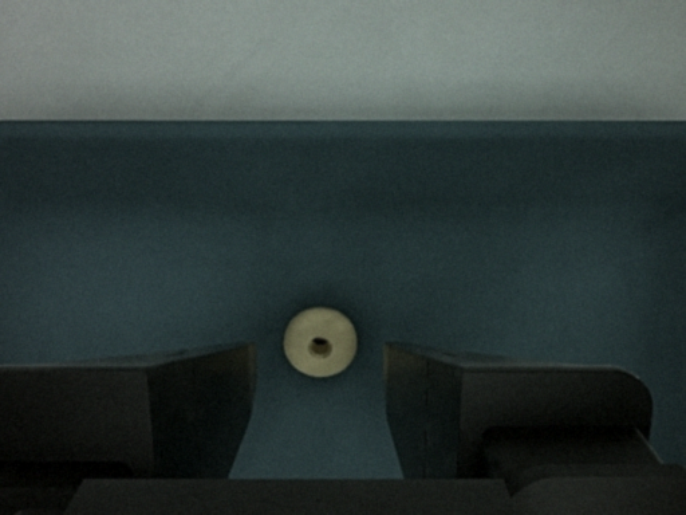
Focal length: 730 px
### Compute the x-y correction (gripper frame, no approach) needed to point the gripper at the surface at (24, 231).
Left 7cm, then up 3cm.

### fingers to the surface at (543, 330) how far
~6cm.

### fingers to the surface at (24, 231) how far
~8cm.

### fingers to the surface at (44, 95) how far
~9cm.

